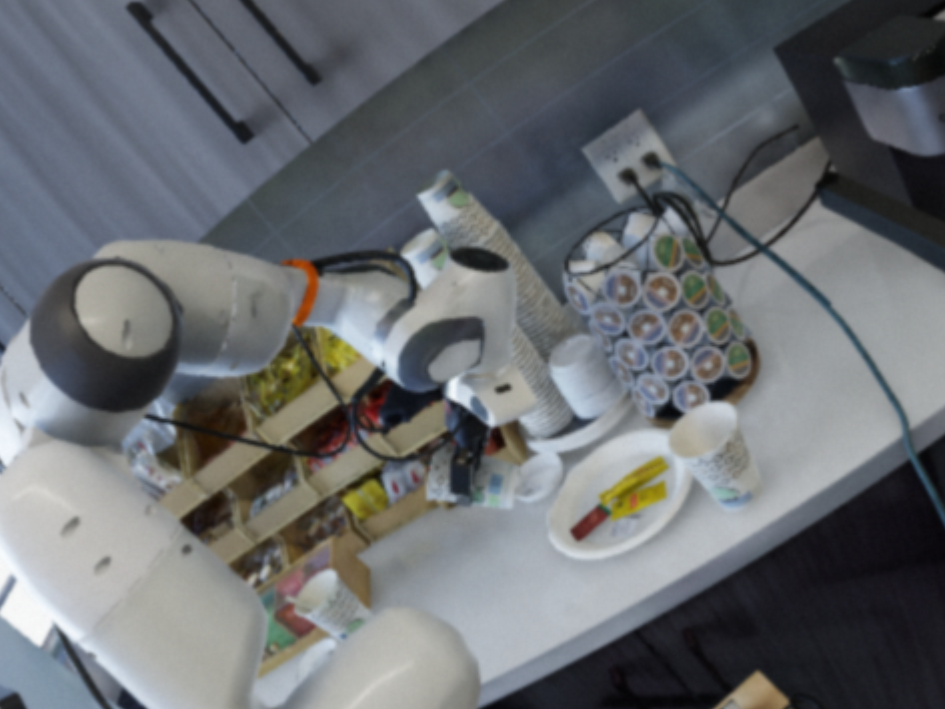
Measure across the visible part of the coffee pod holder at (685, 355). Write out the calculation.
Real span ≈ 18.4 cm
Edge pixels: (604, 354), (718, 282)
Span in pixels = √((718 − 604)² + (354 − 282)²) = 135 px
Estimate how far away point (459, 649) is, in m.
0.500
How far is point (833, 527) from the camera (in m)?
0.814
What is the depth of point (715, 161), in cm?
118.4
